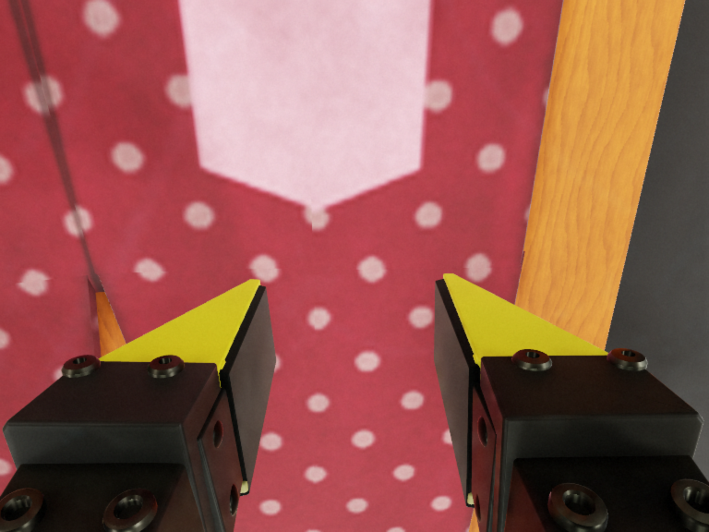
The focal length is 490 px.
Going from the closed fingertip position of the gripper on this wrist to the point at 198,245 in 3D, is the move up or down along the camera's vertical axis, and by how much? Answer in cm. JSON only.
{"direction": "up", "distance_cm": 1.9}

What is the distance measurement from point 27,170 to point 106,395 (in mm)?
112

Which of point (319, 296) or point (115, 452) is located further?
point (319, 296)

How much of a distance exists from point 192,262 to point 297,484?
0.10 metres

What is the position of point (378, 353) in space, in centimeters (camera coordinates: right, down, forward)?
(0.9, 3.1, 17.4)

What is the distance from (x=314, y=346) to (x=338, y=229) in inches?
1.74

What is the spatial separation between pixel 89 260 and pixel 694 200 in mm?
277

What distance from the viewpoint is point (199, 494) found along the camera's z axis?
0.06m

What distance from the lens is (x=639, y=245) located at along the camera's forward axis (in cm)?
25.7

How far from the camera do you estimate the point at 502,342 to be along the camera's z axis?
6.8cm

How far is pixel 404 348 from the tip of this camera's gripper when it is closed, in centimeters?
8.1

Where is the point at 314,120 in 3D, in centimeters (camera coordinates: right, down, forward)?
(-1.2, -4.2, 14.0)

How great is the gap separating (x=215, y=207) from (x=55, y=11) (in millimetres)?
63

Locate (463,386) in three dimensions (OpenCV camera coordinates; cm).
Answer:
(1.5, 1.7, 6.8)

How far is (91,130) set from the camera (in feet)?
0.45

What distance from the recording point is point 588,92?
148 mm

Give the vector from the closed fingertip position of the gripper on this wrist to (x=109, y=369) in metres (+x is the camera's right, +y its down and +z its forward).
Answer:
(-0.031, 0.001, -0.035)

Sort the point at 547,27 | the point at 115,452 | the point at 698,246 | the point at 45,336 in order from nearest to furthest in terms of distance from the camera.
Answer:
the point at 115,452
the point at 547,27
the point at 45,336
the point at 698,246

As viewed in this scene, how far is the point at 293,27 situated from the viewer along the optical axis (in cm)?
12.9

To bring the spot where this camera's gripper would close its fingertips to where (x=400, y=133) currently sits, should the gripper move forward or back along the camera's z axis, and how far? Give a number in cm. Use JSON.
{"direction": "forward", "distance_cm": 4.6}

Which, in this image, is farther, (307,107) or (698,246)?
(698,246)

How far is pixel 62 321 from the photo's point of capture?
0.16 metres

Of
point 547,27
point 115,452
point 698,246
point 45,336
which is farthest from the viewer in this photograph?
point 698,246

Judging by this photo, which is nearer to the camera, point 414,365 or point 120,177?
point 120,177

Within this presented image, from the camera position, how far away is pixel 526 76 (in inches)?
5.50

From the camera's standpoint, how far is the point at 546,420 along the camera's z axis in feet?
0.17

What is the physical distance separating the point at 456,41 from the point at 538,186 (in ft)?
0.18
